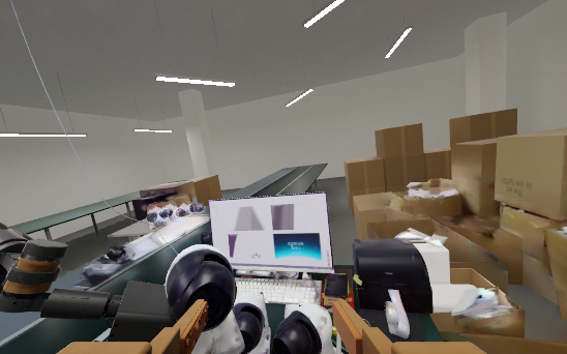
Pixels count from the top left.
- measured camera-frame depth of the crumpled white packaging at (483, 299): 944mm
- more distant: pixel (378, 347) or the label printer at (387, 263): the label printer at (387, 263)
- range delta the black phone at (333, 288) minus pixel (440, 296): -182mm
